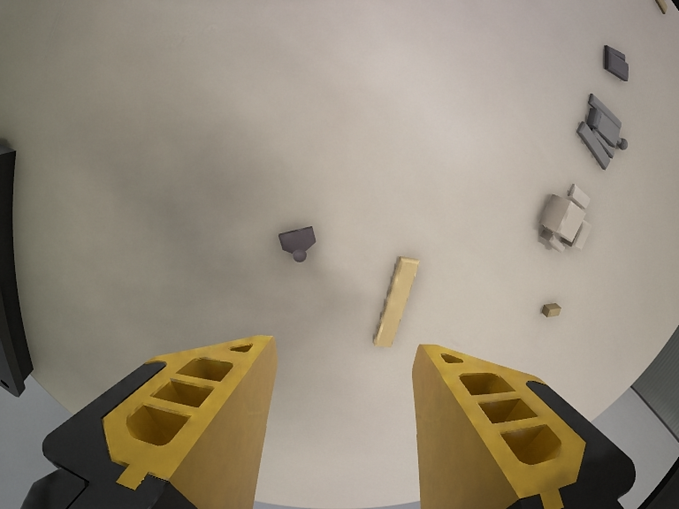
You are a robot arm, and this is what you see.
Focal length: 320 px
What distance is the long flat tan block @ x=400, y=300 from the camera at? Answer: It's 6 inches away.
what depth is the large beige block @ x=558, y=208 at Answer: Its depth is about 5 inches.
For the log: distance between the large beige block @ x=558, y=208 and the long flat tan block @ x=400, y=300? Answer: Best guess: 4 inches.
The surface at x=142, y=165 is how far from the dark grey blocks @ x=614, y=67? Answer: Looks like 10 inches.
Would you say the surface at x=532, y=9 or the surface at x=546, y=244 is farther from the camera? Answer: The surface at x=546, y=244, by depth.
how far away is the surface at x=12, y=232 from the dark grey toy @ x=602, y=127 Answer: approx 14 inches
